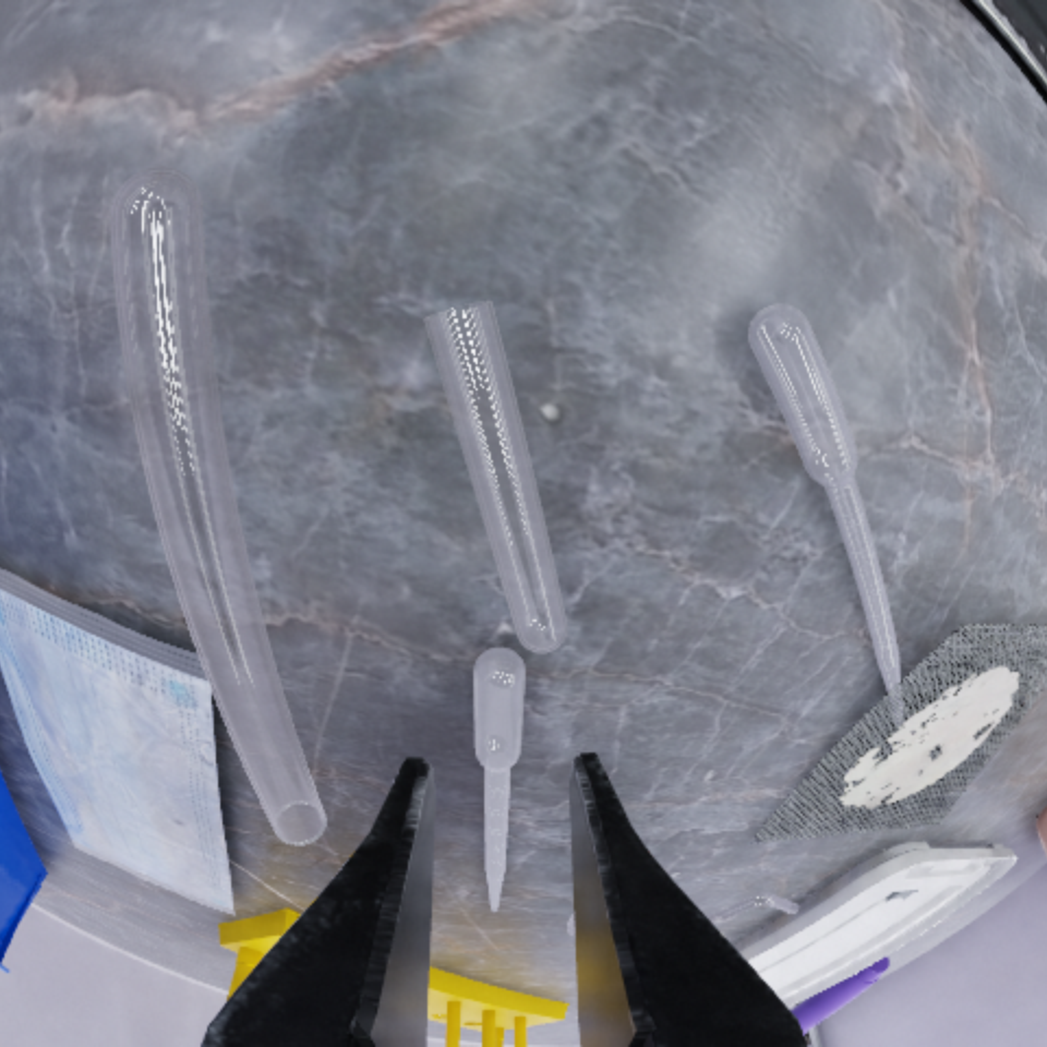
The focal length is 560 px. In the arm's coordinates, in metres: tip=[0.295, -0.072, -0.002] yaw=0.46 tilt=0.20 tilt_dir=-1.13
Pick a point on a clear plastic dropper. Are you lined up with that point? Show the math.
Clear plastic dropper: at (502, 696)
Going straight down, the gripper lands at: (504, 755)
Gap right in the picture ≈ 0.000 m
Gap up in the picture ≈ 0.022 m
Picture right, in the arm's axes = (cos(yaw), sin(yaw)) = (cos(0.46), sin(0.46)) = (0.896, 0.444)
Picture up, in the arm's axes = (-sin(yaw), cos(yaw)) = (-0.444, 0.896)
Move = gap right * picture right + gap up * picture up = 0.000 * (0.896, 0.444) + 0.022 * (-0.444, 0.896) = (-0.010, 0.020) m
New position = tip + move = (0.295, -0.072) + (-0.010, 0.020) = (0.285, -0.052) m
Distance to move = sqrt((-0.010)^2 + 0.020^2) = 0.022 m
Lined up (within 0.02 m)? 0.022 >= 0.02, so no
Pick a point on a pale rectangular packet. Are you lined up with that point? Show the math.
Pale rectangular packet: at (79, 705)
Going straight down, the gripper lands at: (504, 755)
Gap right in the picture ≈ -0.138 m
Gap up in the picture ≈ -0.004 m
Picture right, in the arm's axes = (cos(yaw), sin(yaw)) = (cos(0.46), sin(0.46)) = (0.896, 0.444)
Picture up, in the arm's axes = (-sin(yaw), cos(yaw)) = (-0.444, 0.896)
Move = gap right * picture right + gap up * picture up = -0.138 * (0.896, 0.444) + (-0.004) * (-0.444, 0.896) = (-0.122, -0.065) m
New position = tip + move = (0.295, -0.072) + (-0.122, -0.065) = (0.173, -0.137) m
Distance to move = sqrt((-0.122)^2 + (-0.065)^2) = 0.138 m
Lined up (within 0.02 m)? 0.138 >= 0.02, so no
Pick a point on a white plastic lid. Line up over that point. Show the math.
White plastic lid: at (851, 919)
Going straight down, the gripper lands at: (504, 755)
Gap right in the picture ≈ 0.229 m
Gap up in the picture ≈ -0.229 m
Picture right, in the arm's axes = (cos(yaw), sin(yaw)) = (cos(0.46), sin(0.46)) = (0.896, 0.444)
Picture up, in the arm's axes = (-sin(yaw), cos(yaw)) = (-0.444, 0.896)
Move = gap right * picture right + gap up * picture up = 0.229 * (0.896, 0.444) + (-0.229) * (-0.444, 0.896) = (0.307, -0.104) m
New position = tip + move = (0.295, -0.072) + (0.307, -0.104) = (0.602, -0.176) m
Distance to move = sqrt(0.307^2 + (-0.104)^2) = 0.324 m
Lined up to begin with (within 0.02 m)? 0.324 >= 0.02, so no
